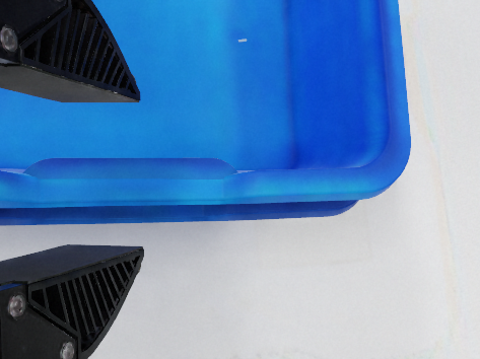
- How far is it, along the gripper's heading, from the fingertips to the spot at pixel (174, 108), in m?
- Estimated 0.119 metres.
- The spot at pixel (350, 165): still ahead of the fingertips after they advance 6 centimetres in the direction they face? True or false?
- True.
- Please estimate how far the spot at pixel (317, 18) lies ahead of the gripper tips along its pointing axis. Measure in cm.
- 13.9 centimetres ahead.
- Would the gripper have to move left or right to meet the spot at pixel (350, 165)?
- It's right for the spot at pixel (350, 165).
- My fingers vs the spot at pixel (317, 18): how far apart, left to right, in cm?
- About 4.8 centimetres to the right, I think.
